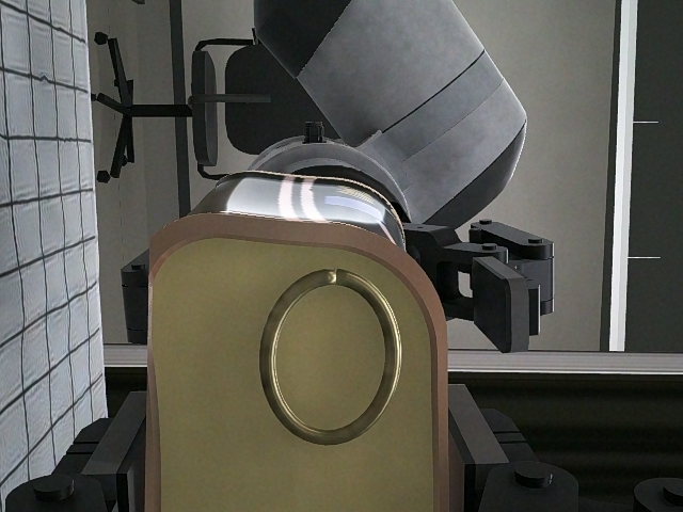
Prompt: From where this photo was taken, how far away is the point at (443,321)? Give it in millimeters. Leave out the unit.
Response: 117

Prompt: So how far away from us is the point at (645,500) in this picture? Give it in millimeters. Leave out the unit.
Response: 105

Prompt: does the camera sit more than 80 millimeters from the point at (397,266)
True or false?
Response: True

